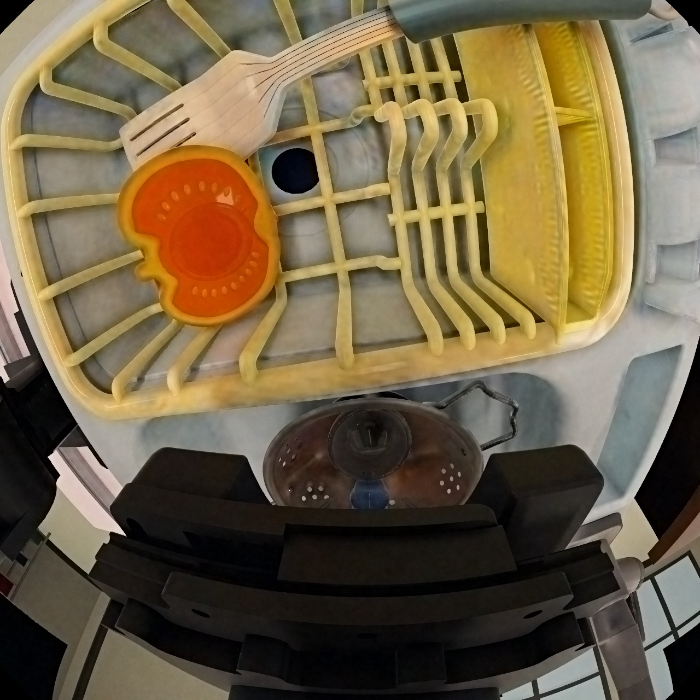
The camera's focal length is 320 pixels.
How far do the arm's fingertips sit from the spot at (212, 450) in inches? 3.6
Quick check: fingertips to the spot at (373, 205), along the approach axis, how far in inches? 0.8
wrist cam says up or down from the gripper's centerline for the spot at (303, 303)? up
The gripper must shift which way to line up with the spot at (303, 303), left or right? left
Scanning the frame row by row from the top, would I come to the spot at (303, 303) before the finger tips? yes
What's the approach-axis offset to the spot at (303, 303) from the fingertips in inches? 0.4
